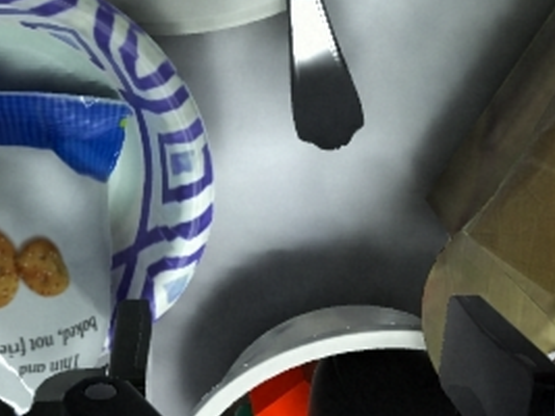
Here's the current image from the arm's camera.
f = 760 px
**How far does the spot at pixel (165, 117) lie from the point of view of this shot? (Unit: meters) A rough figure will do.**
roughly 0.24 m

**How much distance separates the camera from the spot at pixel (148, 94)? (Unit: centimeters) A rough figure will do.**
roughly 23 cm

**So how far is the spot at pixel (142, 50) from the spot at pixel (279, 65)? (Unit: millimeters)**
roughly 62 mm

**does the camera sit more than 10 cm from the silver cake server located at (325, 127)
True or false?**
true

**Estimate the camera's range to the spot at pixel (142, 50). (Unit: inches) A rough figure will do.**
roughly 9 in

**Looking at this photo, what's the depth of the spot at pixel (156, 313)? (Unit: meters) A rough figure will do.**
roughly 0.27 m

